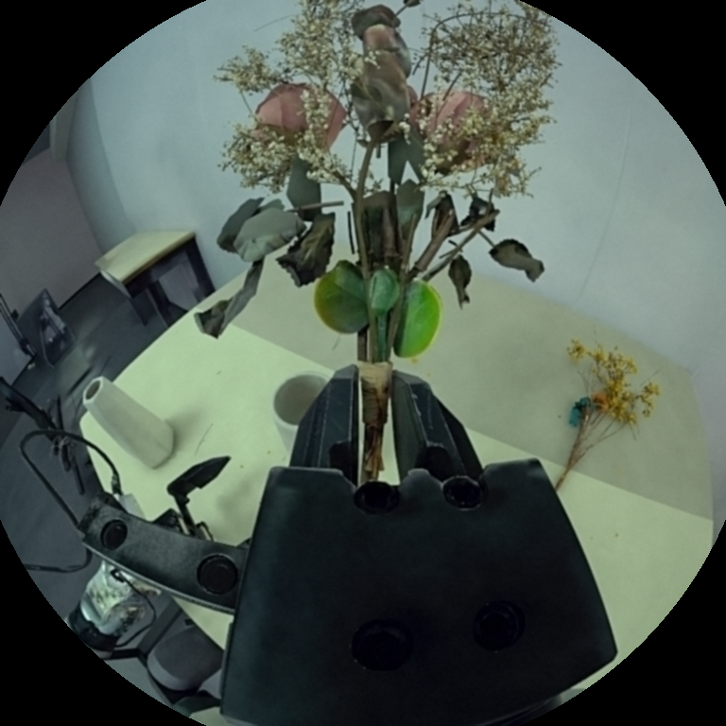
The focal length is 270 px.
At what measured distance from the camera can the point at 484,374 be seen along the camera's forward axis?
14.76 inches

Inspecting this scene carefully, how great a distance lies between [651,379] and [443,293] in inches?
19.54

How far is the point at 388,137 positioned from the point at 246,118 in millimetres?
852

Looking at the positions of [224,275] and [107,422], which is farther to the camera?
[224,275]

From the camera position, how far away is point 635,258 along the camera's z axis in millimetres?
312

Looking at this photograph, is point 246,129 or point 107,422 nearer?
point 246,129

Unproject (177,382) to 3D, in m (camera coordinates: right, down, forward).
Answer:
(-0.325, 0.034, 0.399)

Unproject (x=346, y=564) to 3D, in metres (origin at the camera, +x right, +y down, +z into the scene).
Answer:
(-0.002, 0.019, 0.020)

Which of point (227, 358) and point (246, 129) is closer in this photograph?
point (246, 129)

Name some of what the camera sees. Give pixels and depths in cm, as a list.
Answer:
- white vase (129,431): 24.5 cm
- flower bouquet (364,289): 8.3 cm

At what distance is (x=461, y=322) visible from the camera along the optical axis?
1.487ft

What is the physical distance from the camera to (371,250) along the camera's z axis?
3.54 inches

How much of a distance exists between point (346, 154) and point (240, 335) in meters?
0.476

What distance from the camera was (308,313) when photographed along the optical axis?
494 millimetres

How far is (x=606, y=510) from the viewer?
212mm

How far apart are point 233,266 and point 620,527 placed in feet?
4.707

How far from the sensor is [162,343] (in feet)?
1.554

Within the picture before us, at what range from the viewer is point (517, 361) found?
0.387m
